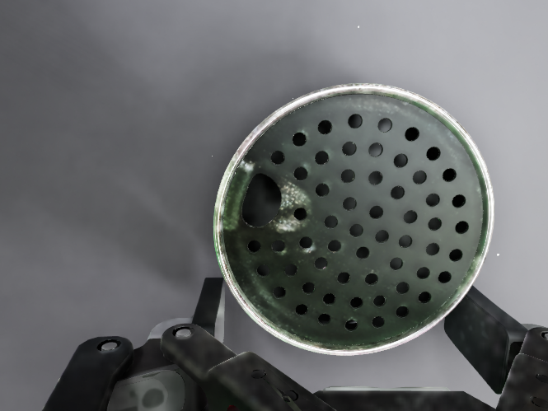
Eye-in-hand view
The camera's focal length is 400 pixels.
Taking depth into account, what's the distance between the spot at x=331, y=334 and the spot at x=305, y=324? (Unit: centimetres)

1.0 centimetres

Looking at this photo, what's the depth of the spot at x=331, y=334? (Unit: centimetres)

13.8 centimetres

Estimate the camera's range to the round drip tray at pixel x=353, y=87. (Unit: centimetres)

11.6 centimetres

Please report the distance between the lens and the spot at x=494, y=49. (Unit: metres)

0.152 metres

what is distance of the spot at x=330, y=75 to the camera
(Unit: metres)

0.151 metres

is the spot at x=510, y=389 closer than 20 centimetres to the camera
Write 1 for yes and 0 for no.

1

